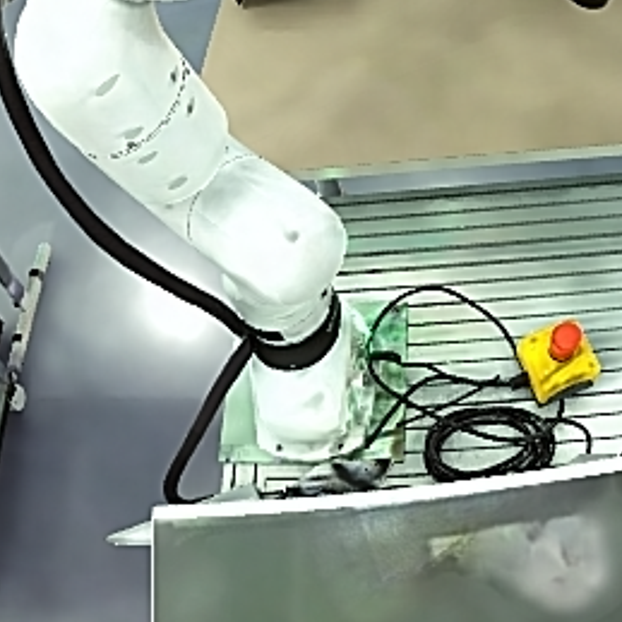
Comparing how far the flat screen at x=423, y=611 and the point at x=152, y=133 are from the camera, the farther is the flat screen at x=423, y=611.
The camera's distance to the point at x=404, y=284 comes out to 107.8cm.
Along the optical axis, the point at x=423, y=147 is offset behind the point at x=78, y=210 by 37.4cm.
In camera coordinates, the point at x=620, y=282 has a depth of 99.0cm.
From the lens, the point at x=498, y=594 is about 79.6cm away.
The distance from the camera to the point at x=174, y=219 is 73.5cm.
